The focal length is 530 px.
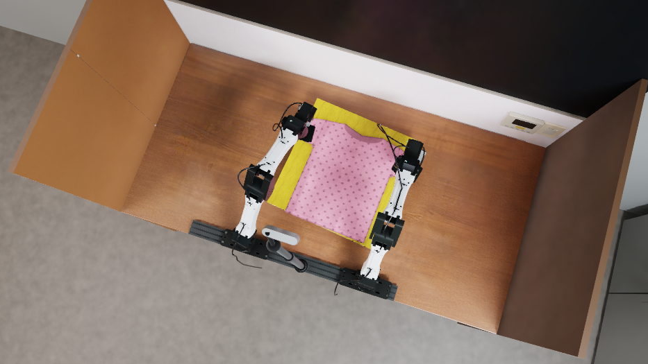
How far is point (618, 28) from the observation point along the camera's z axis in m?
1.312

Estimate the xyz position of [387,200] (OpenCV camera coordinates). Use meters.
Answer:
(0.252, 0.071, 2.094)

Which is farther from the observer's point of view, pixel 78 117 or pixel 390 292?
pixel 390 292

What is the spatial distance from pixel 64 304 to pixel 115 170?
122.7cm

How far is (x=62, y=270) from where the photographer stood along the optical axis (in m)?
2.915

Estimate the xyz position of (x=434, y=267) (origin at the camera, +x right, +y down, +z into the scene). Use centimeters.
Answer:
(43.9, 34.2, 211.4)

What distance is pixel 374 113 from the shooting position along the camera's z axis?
88.74 inches

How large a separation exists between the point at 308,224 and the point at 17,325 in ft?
5.987

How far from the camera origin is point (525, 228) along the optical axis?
6.961 ft

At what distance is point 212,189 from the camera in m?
2.213

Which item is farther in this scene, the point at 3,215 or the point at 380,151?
the point at 3,215

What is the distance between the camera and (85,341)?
9.299 ft

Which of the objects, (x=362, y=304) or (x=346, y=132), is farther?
(x=362, y=304)

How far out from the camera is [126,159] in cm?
211.3

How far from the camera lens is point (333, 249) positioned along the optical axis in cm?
214.4

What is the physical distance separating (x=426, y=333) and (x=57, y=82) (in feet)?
6.856

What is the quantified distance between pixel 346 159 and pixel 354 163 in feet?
0.123
